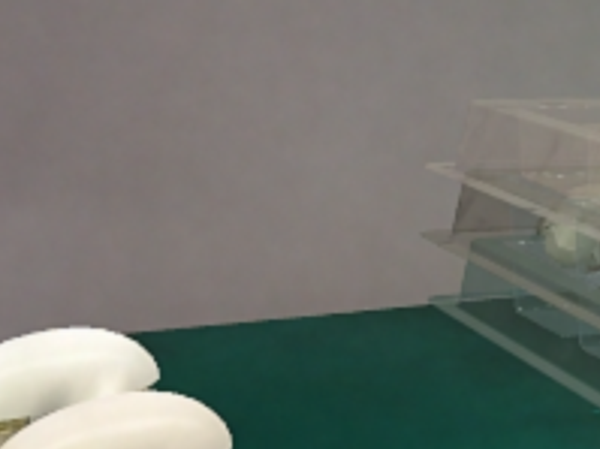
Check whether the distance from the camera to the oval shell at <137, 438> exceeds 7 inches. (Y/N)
Y.

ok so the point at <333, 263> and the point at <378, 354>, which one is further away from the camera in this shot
The point at <333, 263>.

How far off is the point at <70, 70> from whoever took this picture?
46.8 inches.

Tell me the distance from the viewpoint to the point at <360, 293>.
54.2 inches.

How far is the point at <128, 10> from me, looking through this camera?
47.2 inches.

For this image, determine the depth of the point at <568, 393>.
17.0 inches.

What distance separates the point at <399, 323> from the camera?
19.4 inches.

